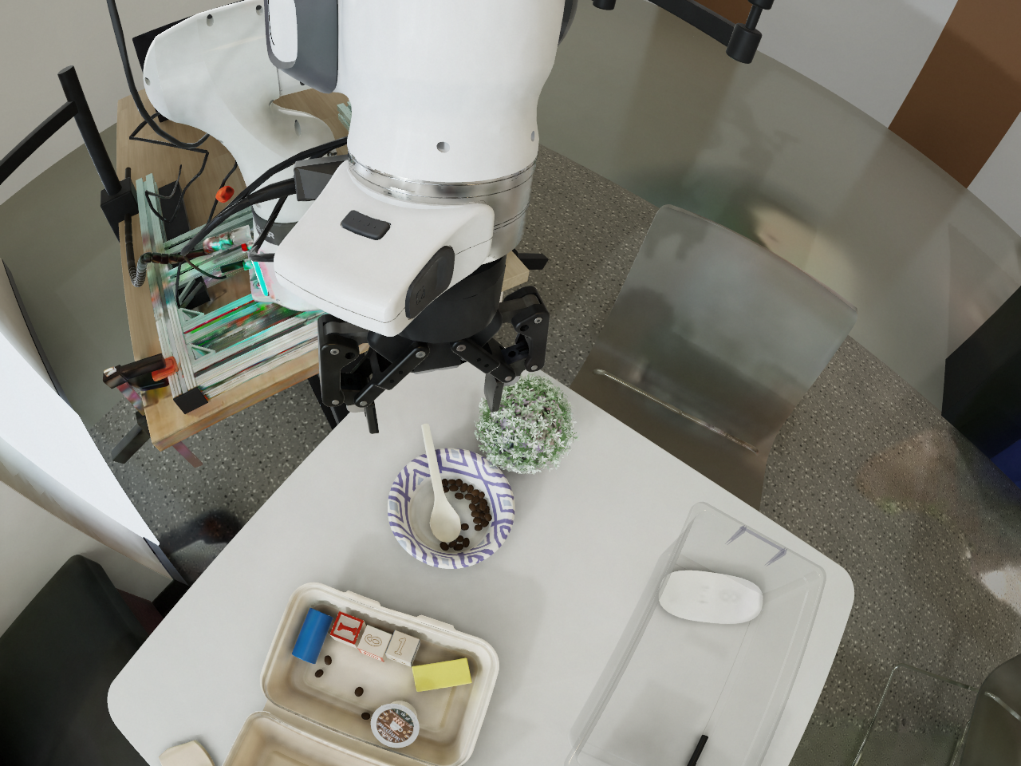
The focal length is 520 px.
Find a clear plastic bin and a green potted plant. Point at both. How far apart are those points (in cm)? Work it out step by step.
Clear plastic bin: pixel (652, 712), depth ≈ 51.7 cm
Green potted plant: pixel (537, 412), depth ≈ 59.2 cm
Offset across the image ≈ 38.2 cm
Depth offset = 59.2 - 51.7 = 7.5 cm
Distance = sqrt(offset across the image^2 + depth offset^2) = sqrt(38.2^2 + 7.5^2) = 38.9 cm
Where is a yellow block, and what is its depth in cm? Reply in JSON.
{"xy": [442, 677], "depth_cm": 49.4}
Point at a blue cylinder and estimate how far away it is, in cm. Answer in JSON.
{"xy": [318, 627], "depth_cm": 50.6}
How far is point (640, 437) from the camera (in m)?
0.71
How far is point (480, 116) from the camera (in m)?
0.18
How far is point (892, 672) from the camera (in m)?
1.18
